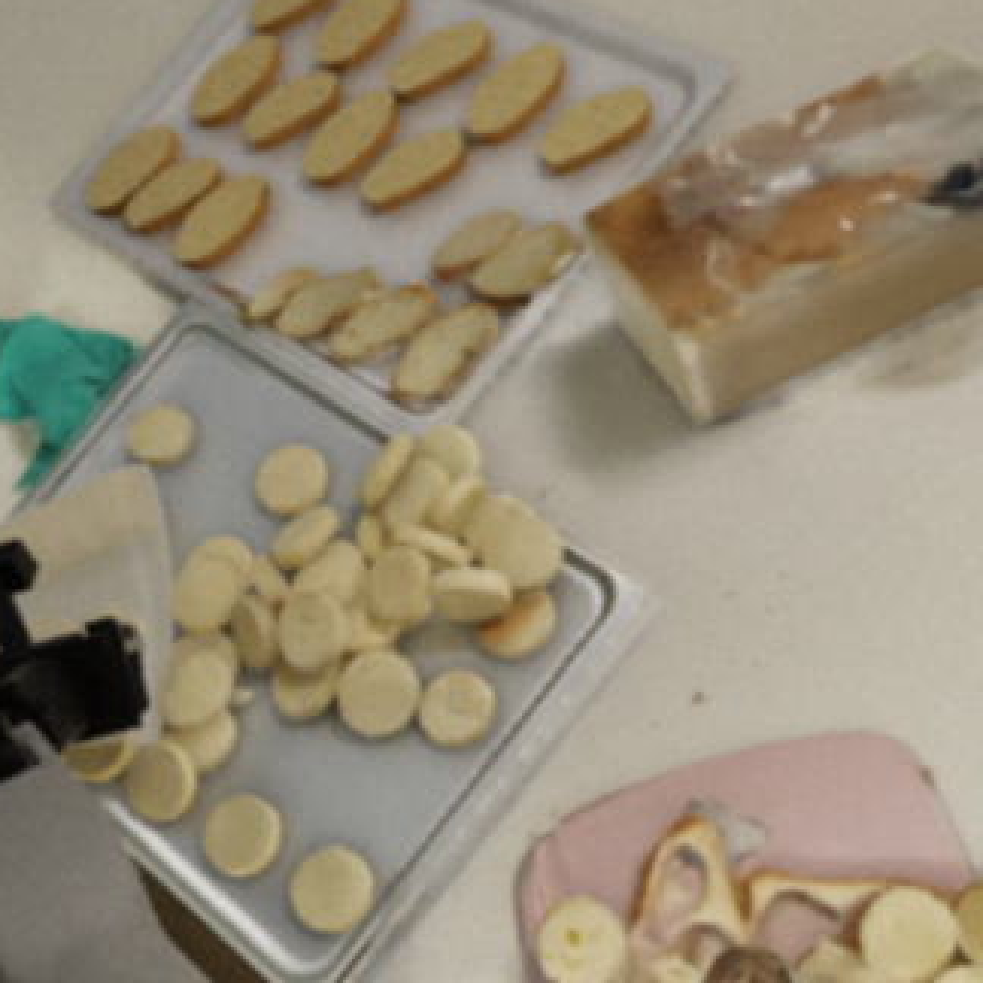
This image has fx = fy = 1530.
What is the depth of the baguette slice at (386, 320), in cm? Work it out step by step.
Real span ≈ 8.9 cm
Endpoints: (327, 351), (436, 296)
Span in pixels = sqrt((436 - 327)^2 + (351 - 296)^2) = 122 px
Depth = focal length * real span / span in pixels = 1530 * 8.9 / 122 = 111.6 cm
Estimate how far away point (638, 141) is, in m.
1.116
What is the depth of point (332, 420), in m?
1.115
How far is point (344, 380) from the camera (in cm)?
111.4
